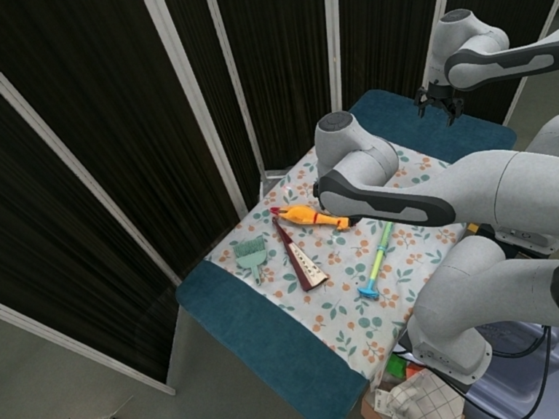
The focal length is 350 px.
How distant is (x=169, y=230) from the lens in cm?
169.2

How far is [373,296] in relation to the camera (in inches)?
43.64

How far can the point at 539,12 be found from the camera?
169.8 centimetres

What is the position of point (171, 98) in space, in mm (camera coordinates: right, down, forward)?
(-403, -414, 1303)

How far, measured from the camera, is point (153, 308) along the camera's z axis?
1.652 metres

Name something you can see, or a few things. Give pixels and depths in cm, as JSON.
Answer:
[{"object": "light green small brush", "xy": [250, 258], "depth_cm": 128.7}, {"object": "yellow rubber chicken", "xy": [309, 216], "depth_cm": 130.1}, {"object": "blue green toy water gun", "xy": [381, 244], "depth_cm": 120.8}]

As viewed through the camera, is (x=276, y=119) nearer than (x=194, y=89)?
No

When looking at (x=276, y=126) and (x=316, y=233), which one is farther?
(x=276, y=126)

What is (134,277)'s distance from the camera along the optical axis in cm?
152.4

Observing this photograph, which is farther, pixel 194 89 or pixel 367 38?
pixel 367 38

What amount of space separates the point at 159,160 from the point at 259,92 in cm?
80.5

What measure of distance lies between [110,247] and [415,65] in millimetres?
1836

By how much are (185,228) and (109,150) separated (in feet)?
1.891

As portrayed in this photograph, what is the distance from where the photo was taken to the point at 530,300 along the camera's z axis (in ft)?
1.858

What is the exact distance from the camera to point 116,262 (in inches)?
55.44

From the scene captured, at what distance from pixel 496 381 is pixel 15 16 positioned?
1.860 m

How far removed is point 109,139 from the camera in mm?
1254

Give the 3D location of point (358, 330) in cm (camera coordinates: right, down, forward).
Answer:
(24.4, 37.4, 107.8)
